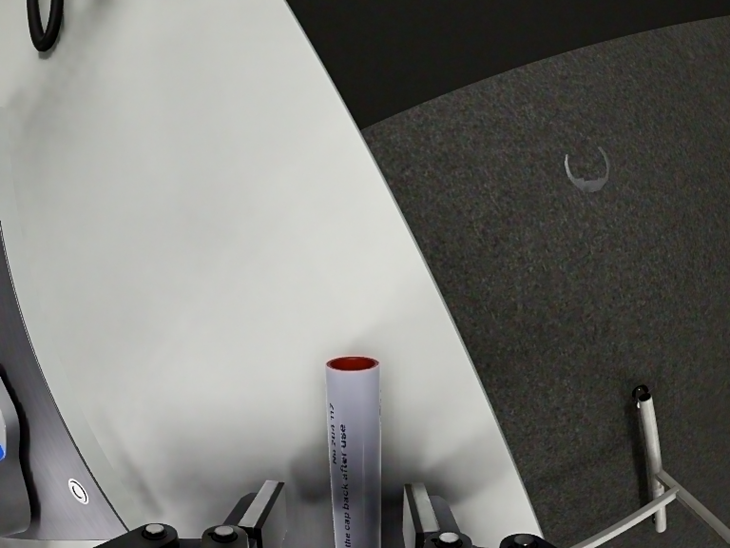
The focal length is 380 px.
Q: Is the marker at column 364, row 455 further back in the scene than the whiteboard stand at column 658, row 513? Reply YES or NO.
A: NO.
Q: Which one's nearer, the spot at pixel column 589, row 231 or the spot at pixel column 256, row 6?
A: That would be the spot at pixel column 256, row 6.
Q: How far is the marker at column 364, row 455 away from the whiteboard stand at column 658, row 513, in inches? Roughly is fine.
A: Around 49 inches.
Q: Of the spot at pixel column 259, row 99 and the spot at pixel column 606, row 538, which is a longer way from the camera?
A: The spot at pixel column 606, row 538 is the farther one.
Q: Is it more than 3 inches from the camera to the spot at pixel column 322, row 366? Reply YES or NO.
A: YES.
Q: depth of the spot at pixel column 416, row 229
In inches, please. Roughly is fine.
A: Somewhere near 34 inches.
